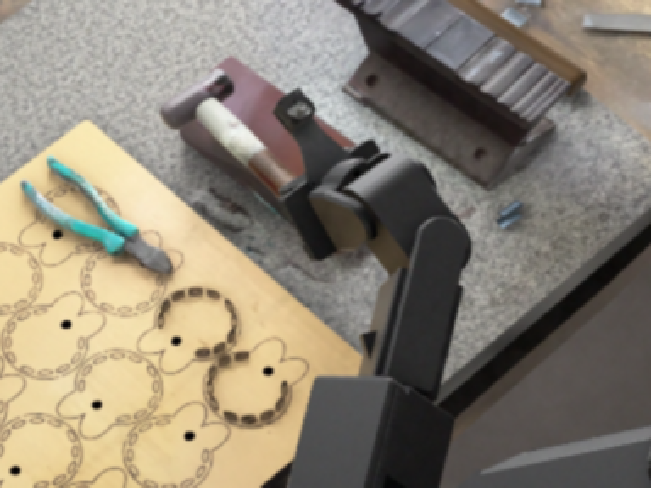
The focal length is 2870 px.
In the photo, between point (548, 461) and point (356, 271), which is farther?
point (356, 271)

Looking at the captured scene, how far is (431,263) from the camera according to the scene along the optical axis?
234.4 cm

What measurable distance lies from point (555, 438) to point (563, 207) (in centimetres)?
103.4

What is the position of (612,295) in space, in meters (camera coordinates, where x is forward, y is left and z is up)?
(2.689, -0.269, -0.048)

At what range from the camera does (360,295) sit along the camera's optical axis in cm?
262.0

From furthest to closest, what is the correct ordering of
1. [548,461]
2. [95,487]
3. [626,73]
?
[626,73], [95,487], [548,461]

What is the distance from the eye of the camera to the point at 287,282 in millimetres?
2632

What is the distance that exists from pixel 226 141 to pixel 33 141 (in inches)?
9.56

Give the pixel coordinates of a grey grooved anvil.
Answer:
(422, 72)

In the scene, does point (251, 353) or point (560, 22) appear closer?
point (251, 353)

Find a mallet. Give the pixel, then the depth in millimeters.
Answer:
(183, 110), 2597 millimeters

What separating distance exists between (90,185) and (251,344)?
0.227 meters

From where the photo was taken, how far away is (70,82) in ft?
9.094

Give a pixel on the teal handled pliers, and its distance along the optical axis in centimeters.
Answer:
(153, 256), 261.5 centimeters

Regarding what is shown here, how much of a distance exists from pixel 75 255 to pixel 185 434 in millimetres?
220

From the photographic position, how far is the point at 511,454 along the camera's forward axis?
364.8 cm

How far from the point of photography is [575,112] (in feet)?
8.954

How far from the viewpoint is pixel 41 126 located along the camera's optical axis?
2.743 m

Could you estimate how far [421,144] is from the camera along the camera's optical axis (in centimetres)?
271.1

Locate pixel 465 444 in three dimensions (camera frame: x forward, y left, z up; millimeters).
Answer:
(3659, -178, -256)

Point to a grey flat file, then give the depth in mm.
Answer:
(634, 22), 2821 mm
